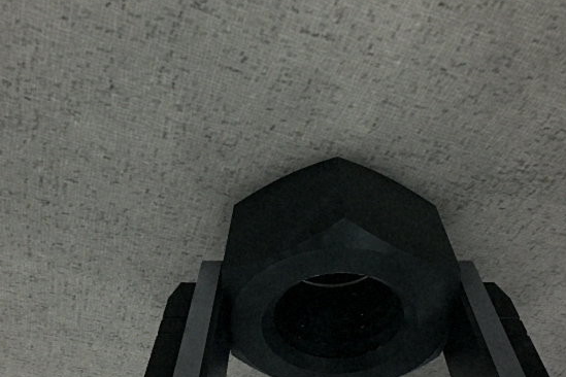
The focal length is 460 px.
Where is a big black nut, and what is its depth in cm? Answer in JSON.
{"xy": [364, 350], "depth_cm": 12.3}
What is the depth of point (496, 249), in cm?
13.8
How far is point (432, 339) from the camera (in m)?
0.112
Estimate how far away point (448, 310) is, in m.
0.107
